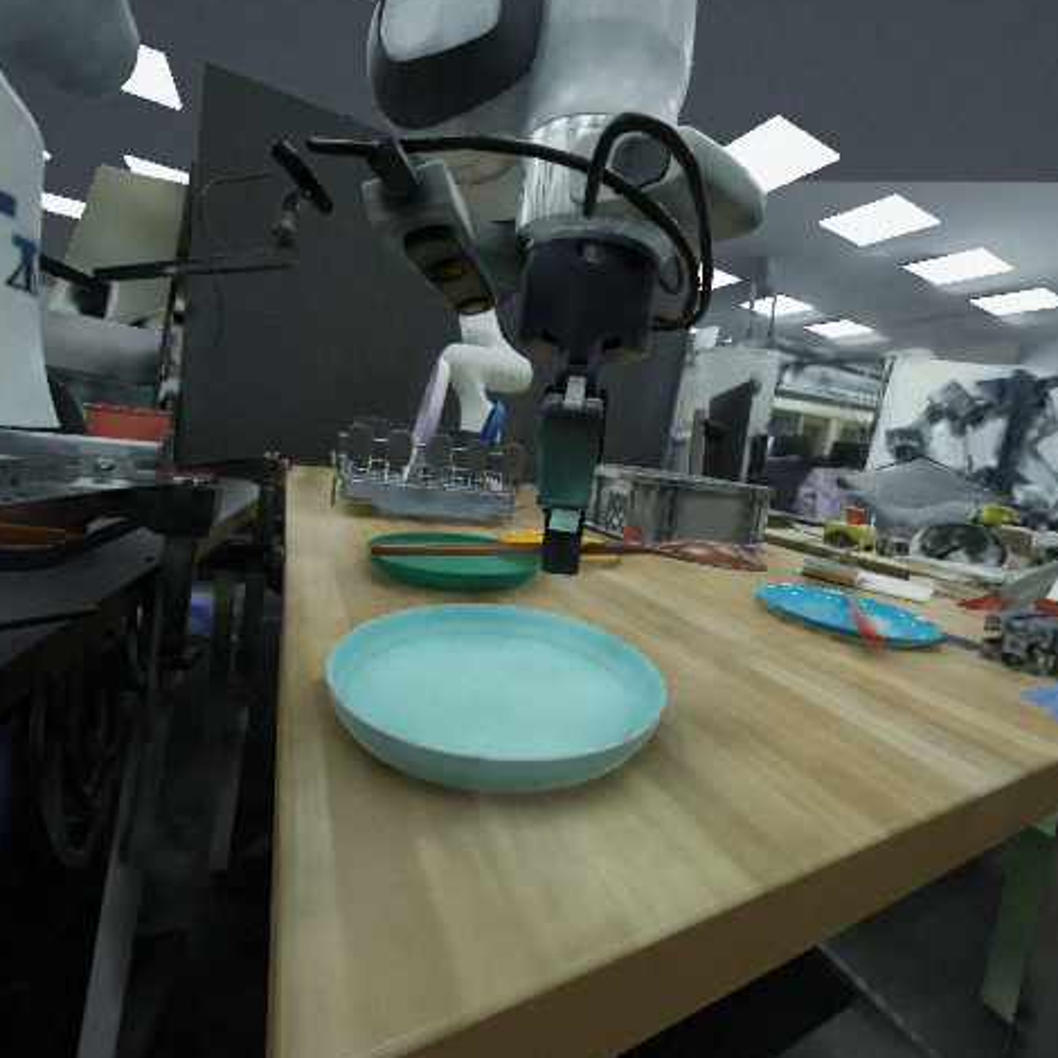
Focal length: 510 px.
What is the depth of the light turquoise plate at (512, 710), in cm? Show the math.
Actual span: about 17.2 cm
Edges: (330, 697), (666, 697)
Span in pixels = 666 - 330 = 336 px
Distance = focal length * actual span / span in pixels = 510 * 17.2 / 336 = 26.1 cm
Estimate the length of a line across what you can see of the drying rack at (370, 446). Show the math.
Actual span: about 32.6 cm
Edges: (335, 459), (522, 479)
Span in pixels = sqrt((522 - 335)^2 + (479 - 459)^2) = 188 px
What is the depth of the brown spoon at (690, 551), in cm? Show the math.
Actual span: about 9.2 cm
Edges: (593, 542), (758, 558)
Span in pixels = sqrt((758 - 593)^2 + (558 - 542)^2) = 166 px
Distance = focal length * actual span / span in pixels = 510 * 9.2 / 166 = 28.3 cm
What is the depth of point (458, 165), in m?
0.30
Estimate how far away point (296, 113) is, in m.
1.43
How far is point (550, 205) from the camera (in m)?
0.25
